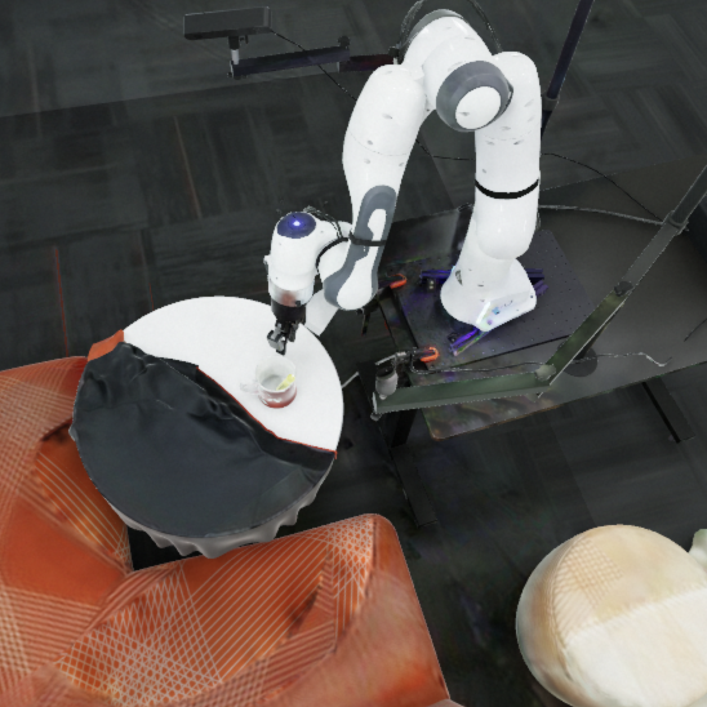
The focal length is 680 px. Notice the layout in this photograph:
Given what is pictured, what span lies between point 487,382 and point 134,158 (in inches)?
93.53

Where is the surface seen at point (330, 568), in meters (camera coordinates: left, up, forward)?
(0.056, -0.529, 1.665)

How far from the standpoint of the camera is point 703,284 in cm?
173.8

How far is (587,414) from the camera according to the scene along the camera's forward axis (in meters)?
2.403

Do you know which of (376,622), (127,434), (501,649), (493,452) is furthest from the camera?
(493,452)

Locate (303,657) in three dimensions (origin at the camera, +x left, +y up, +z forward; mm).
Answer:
(115, -703, 1557)

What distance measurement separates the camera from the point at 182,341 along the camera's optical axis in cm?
164.5

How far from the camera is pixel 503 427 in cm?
235.8

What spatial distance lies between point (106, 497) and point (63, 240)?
1.519 m

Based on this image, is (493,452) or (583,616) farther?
(493,452)

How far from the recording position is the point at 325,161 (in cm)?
292.0

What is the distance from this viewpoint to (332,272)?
122.5 centimetres

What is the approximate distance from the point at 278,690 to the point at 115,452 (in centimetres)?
65.0

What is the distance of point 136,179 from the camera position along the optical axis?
2803 millimetres

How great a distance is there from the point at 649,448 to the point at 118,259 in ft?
6.747

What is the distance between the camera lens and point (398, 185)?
1130 mm

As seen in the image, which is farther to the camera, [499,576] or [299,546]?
[499,576]

